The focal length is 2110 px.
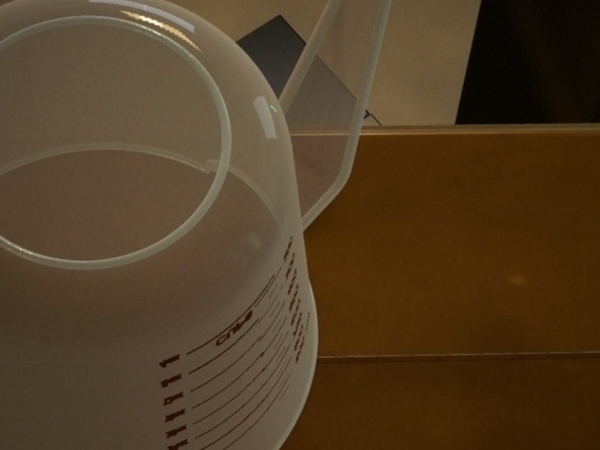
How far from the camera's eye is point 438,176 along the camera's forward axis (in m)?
0.68

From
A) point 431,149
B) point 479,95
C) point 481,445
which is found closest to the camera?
point 481,445

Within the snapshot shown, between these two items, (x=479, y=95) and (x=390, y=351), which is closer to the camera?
(x=390, y=351)

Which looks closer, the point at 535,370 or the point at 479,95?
the point at 535,370

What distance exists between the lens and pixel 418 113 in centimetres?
169.0

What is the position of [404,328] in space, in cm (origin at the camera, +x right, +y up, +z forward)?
(3.2, -3.2, 65.1)

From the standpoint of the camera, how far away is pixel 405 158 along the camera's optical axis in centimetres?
67.7

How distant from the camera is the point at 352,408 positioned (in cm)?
63.8

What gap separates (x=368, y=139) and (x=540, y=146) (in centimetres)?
5.6

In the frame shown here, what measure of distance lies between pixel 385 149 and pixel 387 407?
0.09m

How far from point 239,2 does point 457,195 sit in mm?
1075

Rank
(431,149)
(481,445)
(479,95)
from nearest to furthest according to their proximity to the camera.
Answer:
(481,445), (431,149), (479,95)

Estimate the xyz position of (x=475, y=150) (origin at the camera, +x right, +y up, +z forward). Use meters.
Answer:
(0.057, 0.024, 0.680)

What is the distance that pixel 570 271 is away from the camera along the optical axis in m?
0.66

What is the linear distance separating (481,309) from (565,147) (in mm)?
65

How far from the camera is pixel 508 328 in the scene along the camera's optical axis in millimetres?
652

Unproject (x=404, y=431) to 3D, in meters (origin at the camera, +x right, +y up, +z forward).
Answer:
(0.032, -0.062, 0.635)

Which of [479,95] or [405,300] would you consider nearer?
[405,300]

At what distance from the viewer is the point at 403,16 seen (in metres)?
1.73

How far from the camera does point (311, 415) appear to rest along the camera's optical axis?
636mm

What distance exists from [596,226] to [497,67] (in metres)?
0.50

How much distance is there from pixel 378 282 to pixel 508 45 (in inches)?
19.54

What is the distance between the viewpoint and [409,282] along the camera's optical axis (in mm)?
658
